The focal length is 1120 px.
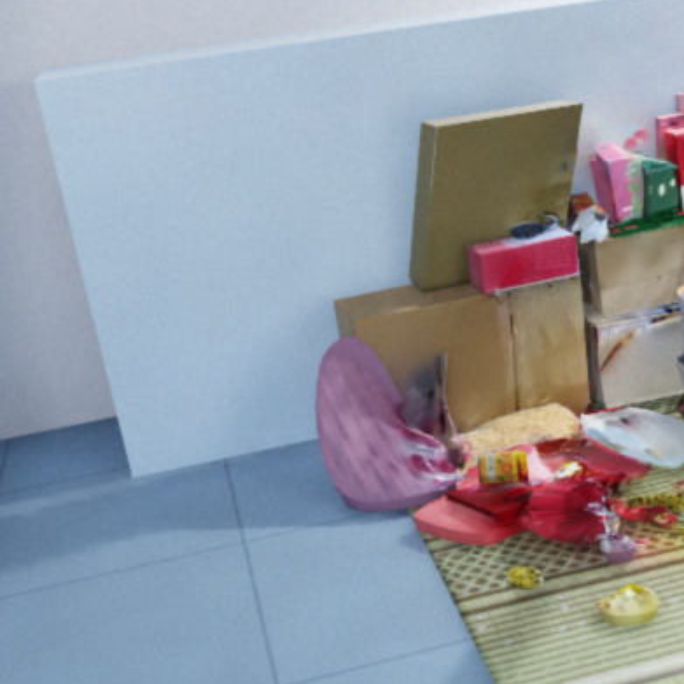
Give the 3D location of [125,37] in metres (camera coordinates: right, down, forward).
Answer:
(-0.482, -0.680, 2.651)

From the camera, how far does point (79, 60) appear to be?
2.648 metres

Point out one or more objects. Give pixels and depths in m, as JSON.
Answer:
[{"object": "red paper fan", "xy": [564, 522], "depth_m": 1.883}, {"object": "olive-brown carton", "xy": [534, 147], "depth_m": 2.265}, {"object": "white disc", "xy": [662, 450], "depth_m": 2.126}]

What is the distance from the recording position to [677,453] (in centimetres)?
209.4

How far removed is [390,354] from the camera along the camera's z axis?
2267mm

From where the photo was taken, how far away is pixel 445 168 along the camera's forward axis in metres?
2.236

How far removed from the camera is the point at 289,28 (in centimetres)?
270.6

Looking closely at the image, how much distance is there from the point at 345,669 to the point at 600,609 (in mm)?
398

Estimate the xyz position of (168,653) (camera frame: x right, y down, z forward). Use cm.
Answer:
(-27.6, 49.8, 178.5)

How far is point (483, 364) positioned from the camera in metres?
2.314

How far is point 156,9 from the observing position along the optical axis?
264.7 cm

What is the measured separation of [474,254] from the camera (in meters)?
2.269
